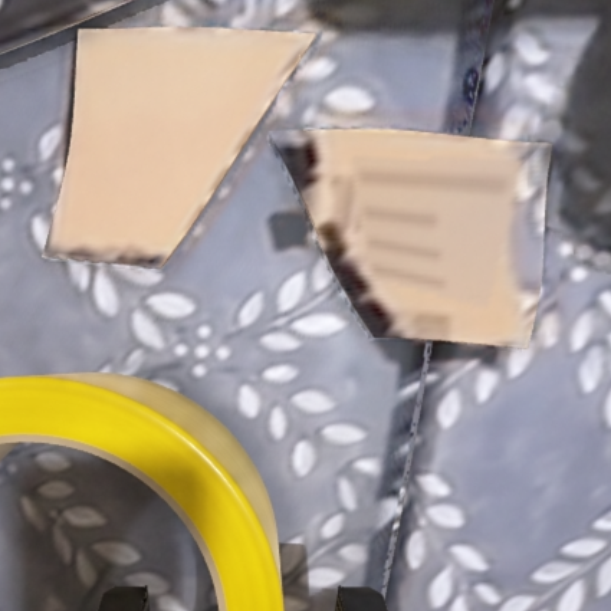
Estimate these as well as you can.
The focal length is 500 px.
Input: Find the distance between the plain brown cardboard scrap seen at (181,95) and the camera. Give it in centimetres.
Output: 14.8 cm.
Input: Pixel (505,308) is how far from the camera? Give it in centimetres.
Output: 15.0 cm.
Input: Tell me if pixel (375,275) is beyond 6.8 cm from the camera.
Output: Yep.
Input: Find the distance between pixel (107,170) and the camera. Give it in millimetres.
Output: 144 mm.
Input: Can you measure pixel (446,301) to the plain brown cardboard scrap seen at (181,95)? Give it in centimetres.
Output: 9.2 cm.
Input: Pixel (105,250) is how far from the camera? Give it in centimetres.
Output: 14.1 cm.
